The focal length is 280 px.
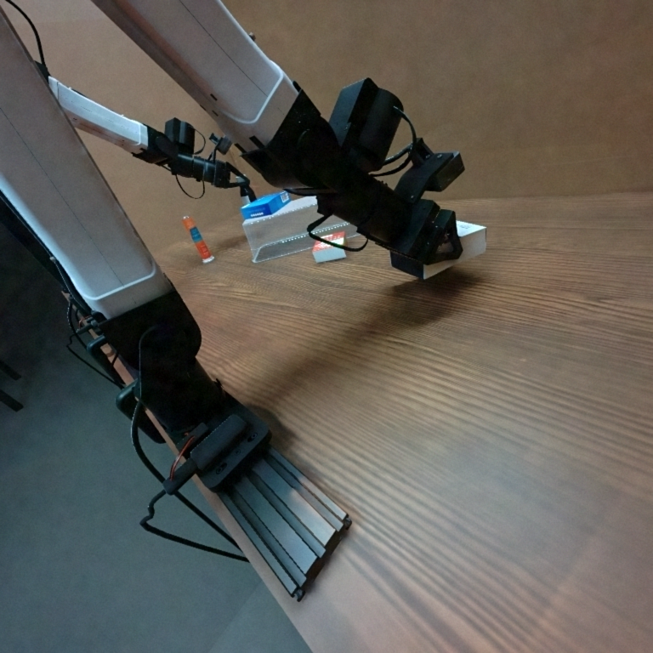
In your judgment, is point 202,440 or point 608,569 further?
point 202,440

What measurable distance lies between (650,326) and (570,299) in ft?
0.245

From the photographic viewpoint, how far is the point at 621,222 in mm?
459

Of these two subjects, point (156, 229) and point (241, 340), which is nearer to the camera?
point (241, 340)

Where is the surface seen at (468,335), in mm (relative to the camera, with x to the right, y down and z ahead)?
(174, 11, 349)

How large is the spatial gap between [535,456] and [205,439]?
0.281m

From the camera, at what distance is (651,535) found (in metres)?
0.176

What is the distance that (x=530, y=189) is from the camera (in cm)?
62.6

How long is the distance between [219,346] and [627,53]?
0.799m

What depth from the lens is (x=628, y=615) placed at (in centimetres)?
15.5

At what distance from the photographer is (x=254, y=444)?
261mm

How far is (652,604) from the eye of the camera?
155 millimetres

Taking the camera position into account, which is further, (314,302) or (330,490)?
(314,302)

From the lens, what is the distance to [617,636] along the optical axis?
0.150 m

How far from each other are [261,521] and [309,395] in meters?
0.139

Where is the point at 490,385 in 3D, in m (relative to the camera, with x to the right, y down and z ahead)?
(0.165, 0.060, 0.287)

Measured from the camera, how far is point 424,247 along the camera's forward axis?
34.9 centimetres

